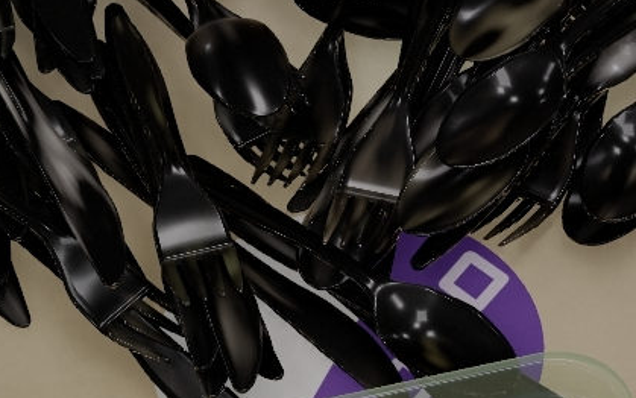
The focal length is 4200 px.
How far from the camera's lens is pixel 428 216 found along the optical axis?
1.286 m

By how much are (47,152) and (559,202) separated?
0.160 metres

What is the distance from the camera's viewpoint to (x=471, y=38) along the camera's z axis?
131.7 cm

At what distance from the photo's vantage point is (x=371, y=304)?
1285mm

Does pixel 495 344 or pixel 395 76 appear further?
pixel 395 76

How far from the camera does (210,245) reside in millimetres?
1273

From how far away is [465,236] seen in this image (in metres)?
1.289

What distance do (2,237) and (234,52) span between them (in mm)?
94

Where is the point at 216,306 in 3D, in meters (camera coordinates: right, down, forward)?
(-0.030, 0.032, 1.256)

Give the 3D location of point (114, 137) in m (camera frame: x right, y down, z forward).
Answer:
(-0.065, -0.020, 1.343)

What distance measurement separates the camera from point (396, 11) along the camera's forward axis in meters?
1.382

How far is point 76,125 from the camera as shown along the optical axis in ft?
4.441

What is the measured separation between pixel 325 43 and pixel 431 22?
35mm

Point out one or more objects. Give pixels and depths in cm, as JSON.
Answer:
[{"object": "black spoon", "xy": [251, 67], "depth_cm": 130.1}, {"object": "black fork", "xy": [78, 268], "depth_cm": 128.7}, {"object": "black knife", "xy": [368, 357], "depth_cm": 127.8}]

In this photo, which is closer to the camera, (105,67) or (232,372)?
(232,372)

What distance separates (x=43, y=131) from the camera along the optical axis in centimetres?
131.2

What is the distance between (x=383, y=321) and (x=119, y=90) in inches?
5.11
